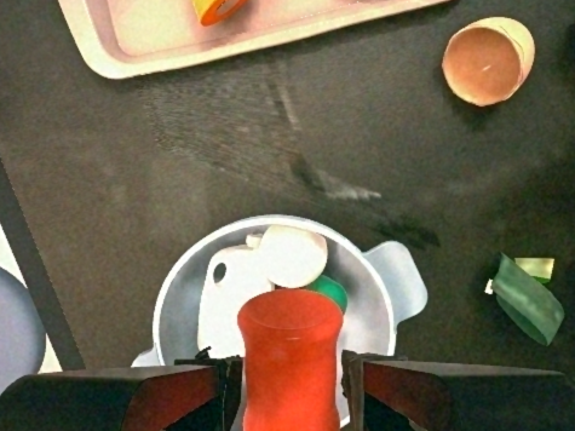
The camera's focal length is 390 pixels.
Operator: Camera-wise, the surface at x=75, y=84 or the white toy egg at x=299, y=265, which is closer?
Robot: white toy egg at x=299, y=265
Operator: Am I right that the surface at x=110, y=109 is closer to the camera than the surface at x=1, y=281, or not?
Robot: yes
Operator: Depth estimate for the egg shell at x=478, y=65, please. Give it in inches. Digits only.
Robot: 8.8
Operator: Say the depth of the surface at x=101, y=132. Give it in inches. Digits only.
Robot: 9.3
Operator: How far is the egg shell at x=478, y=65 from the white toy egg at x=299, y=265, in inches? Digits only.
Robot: 6.1
